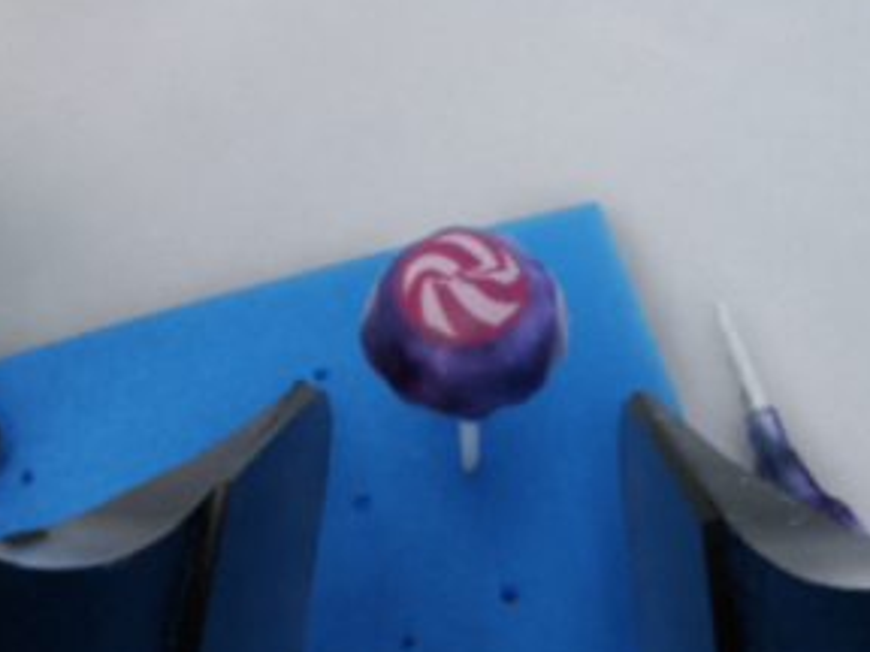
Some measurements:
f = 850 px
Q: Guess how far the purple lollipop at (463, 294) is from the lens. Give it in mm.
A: Roughly 108mm
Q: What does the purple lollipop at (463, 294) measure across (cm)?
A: Roughly 2.6cm
